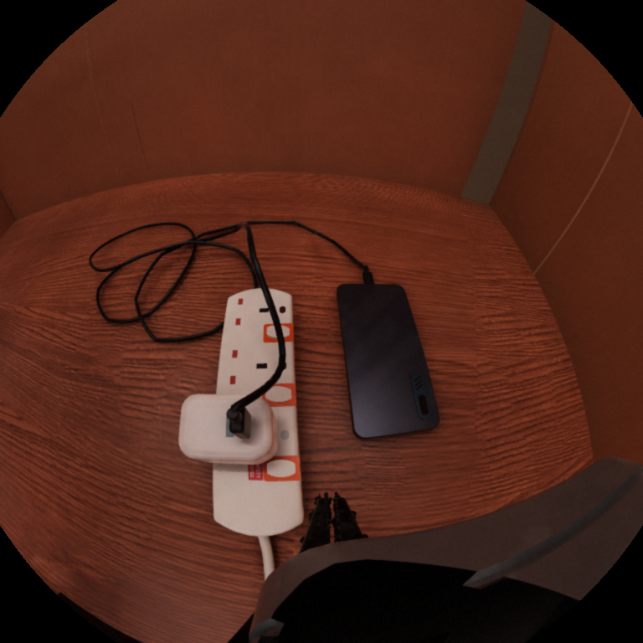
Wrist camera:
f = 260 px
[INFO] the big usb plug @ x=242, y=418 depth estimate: 12 cm
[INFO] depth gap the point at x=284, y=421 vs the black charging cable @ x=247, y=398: 5 cm
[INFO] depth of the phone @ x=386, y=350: 23 cm
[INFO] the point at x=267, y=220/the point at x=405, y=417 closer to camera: The point at x=405, y=417
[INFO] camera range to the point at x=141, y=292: 27 cm
